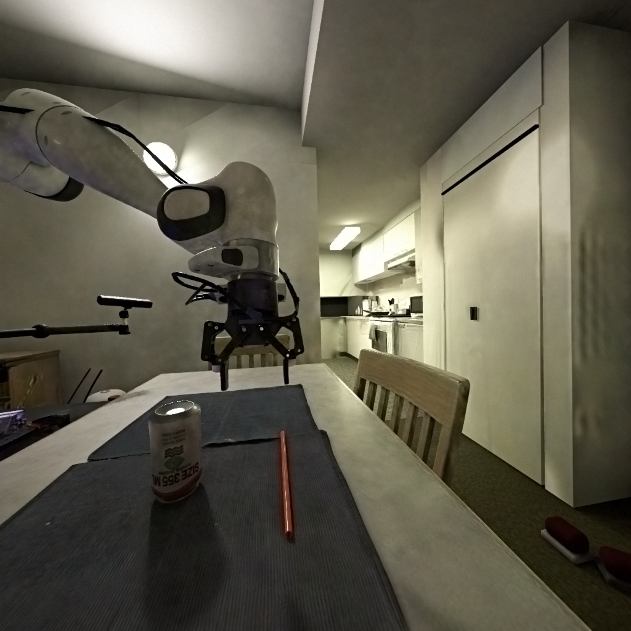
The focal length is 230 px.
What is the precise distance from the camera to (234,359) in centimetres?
189.1

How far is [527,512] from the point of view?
1.141m

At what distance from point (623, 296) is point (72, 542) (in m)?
2.106

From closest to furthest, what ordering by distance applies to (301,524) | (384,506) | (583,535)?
1. (301,524)
2. (384,506)
3. (583,535)

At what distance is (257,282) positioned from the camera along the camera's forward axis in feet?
1.109

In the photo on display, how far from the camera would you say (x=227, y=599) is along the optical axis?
21.1 centimetres

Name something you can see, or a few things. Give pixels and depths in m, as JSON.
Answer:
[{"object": "straw", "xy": [285, 488], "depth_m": 0.330}, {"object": "shoe", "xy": [578, 553], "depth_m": 0.912}, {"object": "can", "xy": [177, 417], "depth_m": 0.319}, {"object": "chair", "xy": [444, 402], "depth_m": 0.465}]

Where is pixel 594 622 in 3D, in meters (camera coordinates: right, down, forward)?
(0.888, 0.978, 0.739)

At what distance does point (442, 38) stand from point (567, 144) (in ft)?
2.704

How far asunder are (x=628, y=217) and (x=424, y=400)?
166.4cm

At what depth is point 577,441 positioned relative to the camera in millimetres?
1156

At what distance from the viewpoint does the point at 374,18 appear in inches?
43.34

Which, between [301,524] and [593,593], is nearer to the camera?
[301,524]

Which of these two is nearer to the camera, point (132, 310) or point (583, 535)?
point (583, 535)

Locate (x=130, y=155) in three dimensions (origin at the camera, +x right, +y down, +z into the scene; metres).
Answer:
(-0.322, -0.278, 0.403)

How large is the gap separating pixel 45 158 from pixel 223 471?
593 millimetres

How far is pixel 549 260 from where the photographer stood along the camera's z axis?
123.0 centimetres

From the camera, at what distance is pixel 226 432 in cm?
50.7
